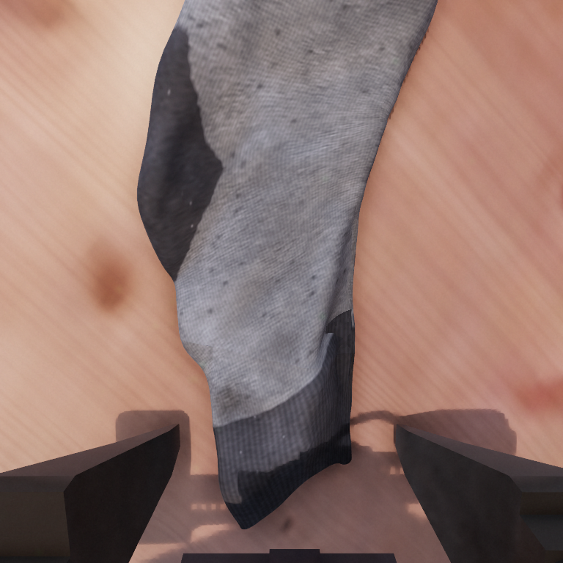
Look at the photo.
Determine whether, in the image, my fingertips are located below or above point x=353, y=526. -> Above.
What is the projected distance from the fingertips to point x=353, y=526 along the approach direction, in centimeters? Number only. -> 0.9
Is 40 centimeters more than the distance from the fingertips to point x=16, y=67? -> Yes.
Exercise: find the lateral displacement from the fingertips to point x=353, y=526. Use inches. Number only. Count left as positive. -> -1.2
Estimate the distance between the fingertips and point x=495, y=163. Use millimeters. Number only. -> 133
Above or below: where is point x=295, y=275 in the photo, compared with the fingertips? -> Above.
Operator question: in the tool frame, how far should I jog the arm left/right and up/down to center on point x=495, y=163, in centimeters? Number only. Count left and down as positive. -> -8.0, -10.6
